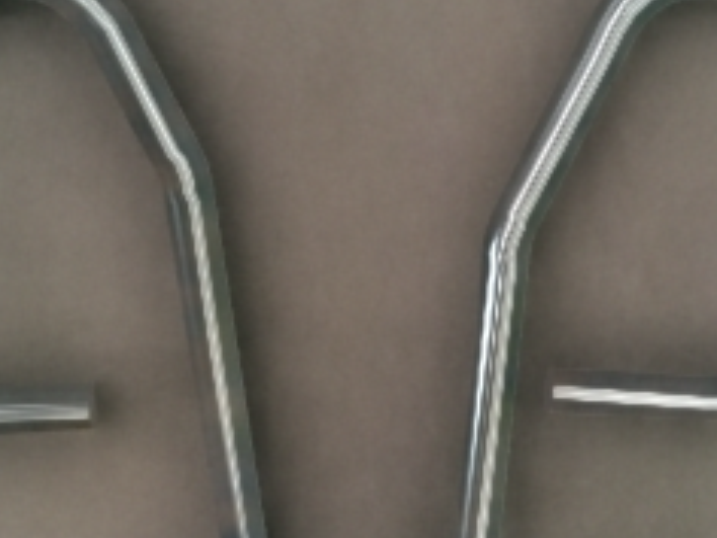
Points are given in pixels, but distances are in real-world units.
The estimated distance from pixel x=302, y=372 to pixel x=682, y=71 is 4.9 cm.
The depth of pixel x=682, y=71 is 13.1 cm.
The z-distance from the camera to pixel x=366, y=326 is 13.8 cm.
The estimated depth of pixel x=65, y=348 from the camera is 13.7 cm.
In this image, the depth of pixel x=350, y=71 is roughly 13.0 cm.
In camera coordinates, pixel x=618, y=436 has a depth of 14.4 cm.
